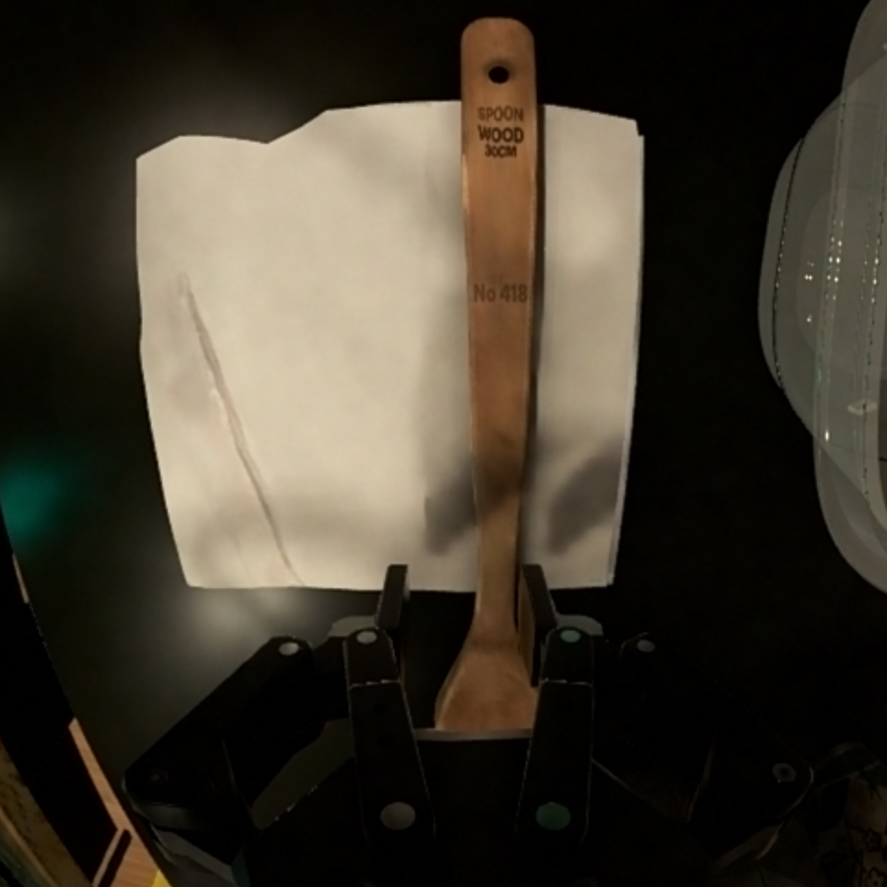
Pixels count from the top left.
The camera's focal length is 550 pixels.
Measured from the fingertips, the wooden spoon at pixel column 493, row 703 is 6.5 cm away.
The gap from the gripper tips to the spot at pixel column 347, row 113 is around 15.7 cm.
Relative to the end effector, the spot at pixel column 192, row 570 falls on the left.
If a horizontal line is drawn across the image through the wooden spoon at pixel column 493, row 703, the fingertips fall above it.
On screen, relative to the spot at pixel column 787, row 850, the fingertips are higher.
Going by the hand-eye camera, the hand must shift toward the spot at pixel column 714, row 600 down.
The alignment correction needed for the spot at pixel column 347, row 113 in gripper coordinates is 3.6 cm left and 15.2 cm up.
